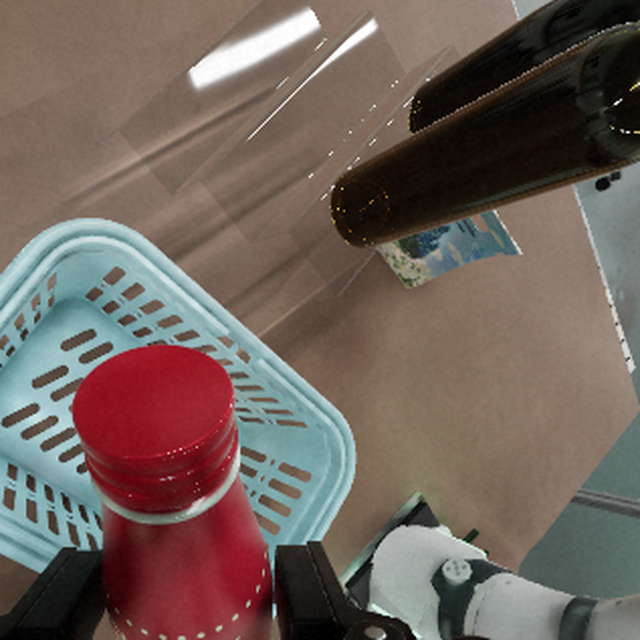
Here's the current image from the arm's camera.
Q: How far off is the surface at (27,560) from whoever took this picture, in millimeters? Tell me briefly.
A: That's 251 millimetres.
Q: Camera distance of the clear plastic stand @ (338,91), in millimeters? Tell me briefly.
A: It's roughly 562 millimetres from the lens.
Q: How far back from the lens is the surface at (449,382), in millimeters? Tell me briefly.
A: It's about 768 millimetres away.
